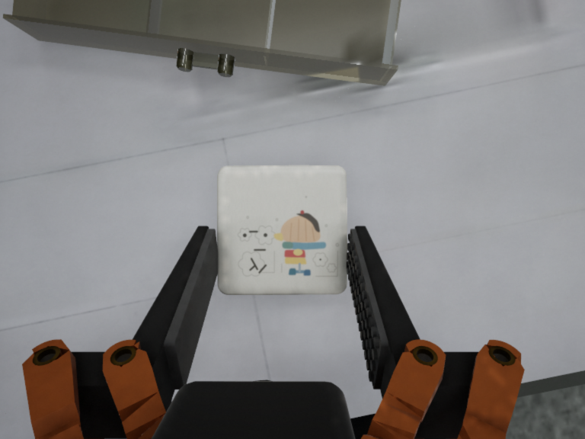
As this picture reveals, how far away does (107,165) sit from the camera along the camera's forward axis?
23.8 centimetres

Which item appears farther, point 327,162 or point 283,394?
point 327,162

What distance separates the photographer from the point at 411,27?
23.8 cm

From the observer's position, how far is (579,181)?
0.238 metres

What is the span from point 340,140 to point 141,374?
0.611ft

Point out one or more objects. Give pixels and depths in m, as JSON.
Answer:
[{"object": "white square block", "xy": [283, 205], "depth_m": 0.162}]

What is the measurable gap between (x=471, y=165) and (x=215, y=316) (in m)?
0.190

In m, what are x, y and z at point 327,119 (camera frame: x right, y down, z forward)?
(0.023, -0.064, 0.238)

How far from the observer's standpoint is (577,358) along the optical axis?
0.781 ft

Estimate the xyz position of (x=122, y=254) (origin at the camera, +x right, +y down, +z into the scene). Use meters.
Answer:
(-0.109, 0.023, 0.238)

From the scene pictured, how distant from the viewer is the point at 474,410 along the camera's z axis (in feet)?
0.267

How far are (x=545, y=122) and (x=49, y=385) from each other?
0.284 meters

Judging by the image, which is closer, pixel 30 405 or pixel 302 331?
pixel 30 405

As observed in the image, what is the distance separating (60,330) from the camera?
238 millimetres

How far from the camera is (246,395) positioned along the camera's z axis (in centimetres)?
4.8

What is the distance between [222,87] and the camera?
238mm

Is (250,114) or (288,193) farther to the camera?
(250,114)

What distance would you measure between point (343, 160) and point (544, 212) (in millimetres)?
133
